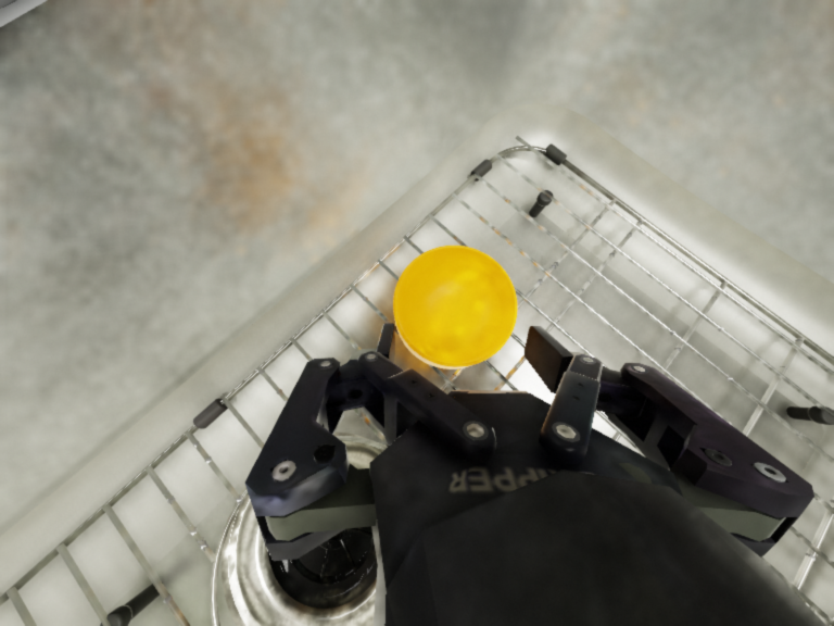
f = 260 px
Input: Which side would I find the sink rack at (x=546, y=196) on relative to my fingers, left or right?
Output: Right.
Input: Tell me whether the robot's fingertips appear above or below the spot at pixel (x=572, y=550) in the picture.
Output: Above.
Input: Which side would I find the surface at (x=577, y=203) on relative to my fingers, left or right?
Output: Right.
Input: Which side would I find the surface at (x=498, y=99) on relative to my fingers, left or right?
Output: Right.
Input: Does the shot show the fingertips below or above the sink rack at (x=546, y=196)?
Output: Below.
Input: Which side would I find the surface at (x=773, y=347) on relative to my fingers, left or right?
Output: Right.
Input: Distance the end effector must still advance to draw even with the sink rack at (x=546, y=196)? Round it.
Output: Approximately 0.07 meters.
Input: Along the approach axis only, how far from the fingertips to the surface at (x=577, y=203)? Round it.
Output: Approximately 0.09 meters.
